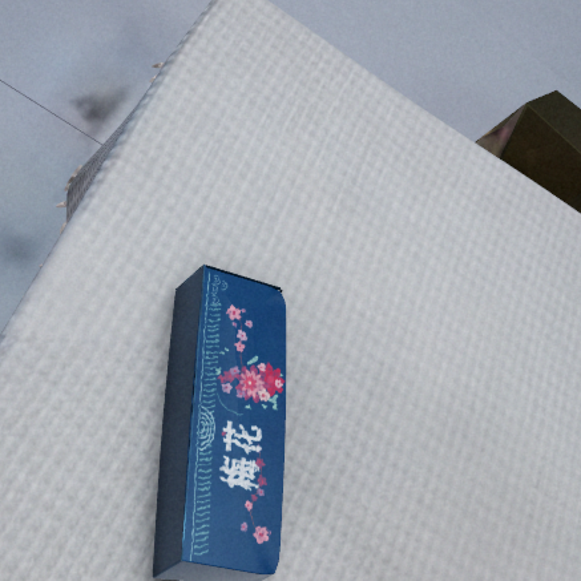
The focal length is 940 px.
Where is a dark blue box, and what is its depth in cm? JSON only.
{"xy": [220, 419], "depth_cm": 49.2}
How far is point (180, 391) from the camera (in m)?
0.51
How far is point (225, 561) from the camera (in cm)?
45.9
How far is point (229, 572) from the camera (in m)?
0.47
